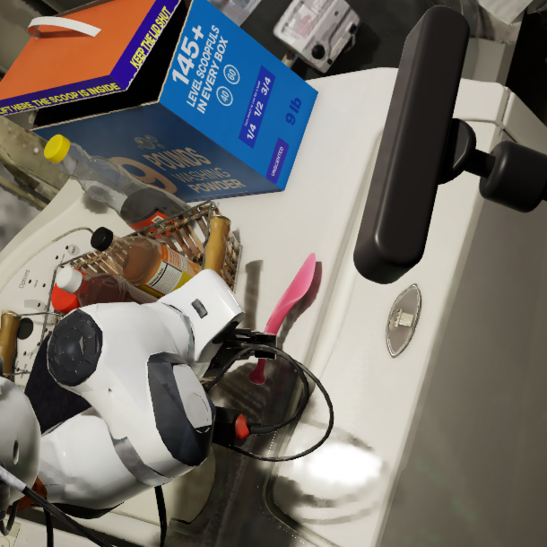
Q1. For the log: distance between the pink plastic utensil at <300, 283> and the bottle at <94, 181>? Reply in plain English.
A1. Going straight from the pink plastic utensil at <300, 283> to the bottle at <94, 181> covers 0.34 meters.

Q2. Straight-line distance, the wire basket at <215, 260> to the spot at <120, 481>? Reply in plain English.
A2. The distance of the wire basket at <215, 260> from the spot at <120, 481> is about 0.34 meters.

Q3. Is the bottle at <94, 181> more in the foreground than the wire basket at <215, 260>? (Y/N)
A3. N

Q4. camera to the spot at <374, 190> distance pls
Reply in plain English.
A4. The distance between the lens and the spot at <374, 190> is 0.57 meters.

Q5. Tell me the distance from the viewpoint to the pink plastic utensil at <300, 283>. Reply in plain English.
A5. The distance between the lens and the pink plastic utensil at <300, 283> is 1.26 meters.

